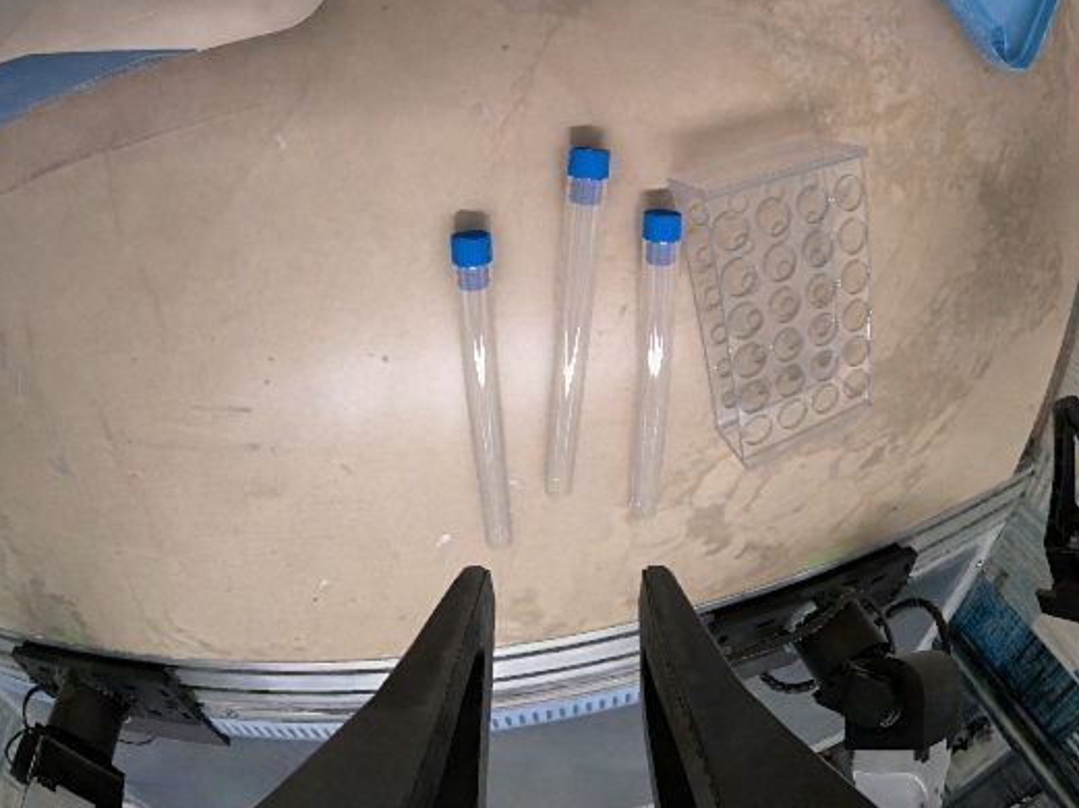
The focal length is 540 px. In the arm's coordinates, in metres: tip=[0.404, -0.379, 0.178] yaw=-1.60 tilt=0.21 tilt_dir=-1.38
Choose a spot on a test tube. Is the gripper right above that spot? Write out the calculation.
Test tube: pixel (651, 322)
Where the gripper would land: (498, 317)
Error right in the picture ≈ 0.061 m
Error up in the picture ≈ -0.002 m
Picture right, in the arm's axes = (cos(yaw), sin(yaw)) = (cos(-1.60), sin(-1.60)) = (-0.029, -1.000)
Picture up, in the arm's axes = (-sin(yaw), cos(yaw)) = (1.000, -0.029)
Move = error right × picture right + error up × picture up = 0.061 × (-0.029, -1.000) + (-0.002) × (1.000, -0.029) = (-0.004, -0.061) m
New position = tip + move = (0.404, -0.379) + (-0.004, -0.061) = (0.400, -0.440) m
Distance to move = √((-0.004)² + (-0.061)²) = 0.061 m
Lined up (within 0.02 m)? 0.061 ≥ 0.02, so no
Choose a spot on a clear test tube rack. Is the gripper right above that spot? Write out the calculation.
Clear test tube rack: pixel (740, 208)
Where the gripper would land: (498, 317)
Error right in the picture ≈ 0.087 m
Error up in the picture ≈ 0.049 m
Picture right, in the arm's axes = (cos(yaw), sin(yaw)) = (cos(-1.60), sin(-1.60)) = (-0.029, -1.000)
Picture up, in the arm's axes = (-sin(yaw), cos(yaw)) = (1.000, -0.029)
Move = error right × picture right + error up × picture up = 0.087 × (-0.029, -1.000) + 0.049 × (1.000, -0.029) = (0.046, -0.088) m
New position = tip + move = (0.404, -0.379) + (0.046, -0.088) = (0.450, -0.467) m
Distance to move = √(0.046² + (-0.088)²) = 0.099 m
Lined up (within 0.02 m)? 0.099 ≥ 0.02, so no
